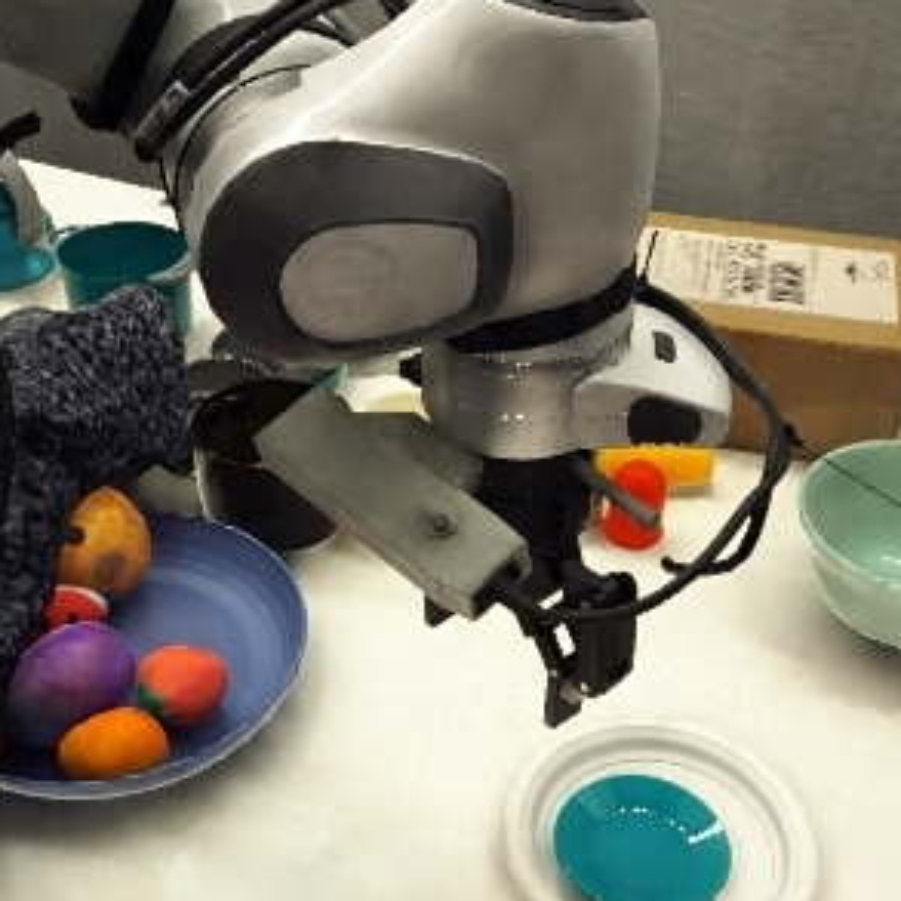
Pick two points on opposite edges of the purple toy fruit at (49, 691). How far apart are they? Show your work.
True size ≈ 8.2 cm
Edge pixels: (3, 719), (128, 645)
Apparent size = sqrt((128 - 3)^2 + (719 - 645)^2) = 145 px
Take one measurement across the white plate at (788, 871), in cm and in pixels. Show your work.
True size ≈ 17.6 cm
Edge pixels: (501, 844), (817, 844)
Apparent size = 817 - 501 = 316 px
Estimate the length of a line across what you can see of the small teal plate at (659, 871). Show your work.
True size ≈ 10.0 cm
Edge pixels: (554, 847), (731, 847)
Apparent size = 731 - 554 = 177 px
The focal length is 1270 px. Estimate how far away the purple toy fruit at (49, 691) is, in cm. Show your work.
Depth = focal length * true size / apparent size = 1270 * 8.2 / 145 = 71.8 cm
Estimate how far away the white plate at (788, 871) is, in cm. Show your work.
Depth = focal length * true size / apparent size = 1270 * 17.6 / 316 = 70.7 cm
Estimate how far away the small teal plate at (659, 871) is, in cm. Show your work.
Depth = focal length * true size / apparent size = 1270 * 10.0 / 177 = 71.8 cm
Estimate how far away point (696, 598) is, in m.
0.89
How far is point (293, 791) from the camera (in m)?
0.75
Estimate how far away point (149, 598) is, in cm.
86.7
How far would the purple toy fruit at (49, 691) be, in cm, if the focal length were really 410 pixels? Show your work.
Depth = focal length * true size / apparent size = 410 * 8.2 / 145 = 23.2 cm
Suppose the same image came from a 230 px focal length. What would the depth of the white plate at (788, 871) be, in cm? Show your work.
Depth = focal length * true size / apparent size = 230 * 17.6 / 316 = 12.8 cm
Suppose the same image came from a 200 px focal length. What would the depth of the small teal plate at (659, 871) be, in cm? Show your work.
Depth = focal length * true size / apparent size = 200 * 10.0 / 177 = 11.3 cm
